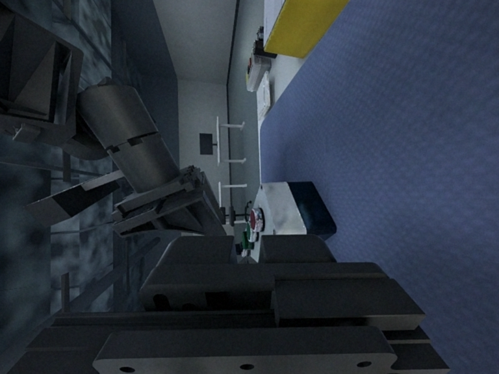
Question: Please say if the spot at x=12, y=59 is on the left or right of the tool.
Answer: Should be left.

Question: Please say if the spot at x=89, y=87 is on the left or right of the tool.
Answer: Should be left.

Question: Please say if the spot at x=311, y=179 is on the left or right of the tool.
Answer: Should be right.

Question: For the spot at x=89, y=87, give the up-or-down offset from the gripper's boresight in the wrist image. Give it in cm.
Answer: Should be 15.0 cm up.

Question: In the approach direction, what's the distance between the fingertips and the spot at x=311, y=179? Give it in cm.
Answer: 7.8 cm forward.

